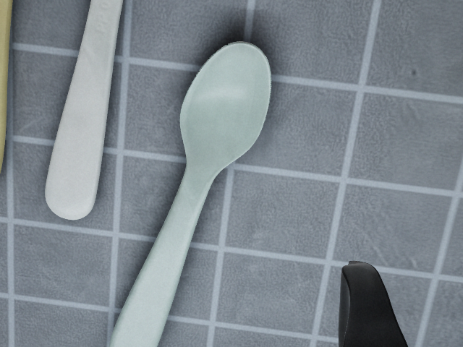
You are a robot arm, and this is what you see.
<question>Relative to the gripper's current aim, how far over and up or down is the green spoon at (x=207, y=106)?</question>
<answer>0.058 metres left, 0.011 metres up.</answer>
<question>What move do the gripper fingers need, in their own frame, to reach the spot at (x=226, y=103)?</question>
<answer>0.051 metres left, 0.013 metres up, 0.110 metres forward.</answer>
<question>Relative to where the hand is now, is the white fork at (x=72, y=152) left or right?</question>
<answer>Left.</answer>
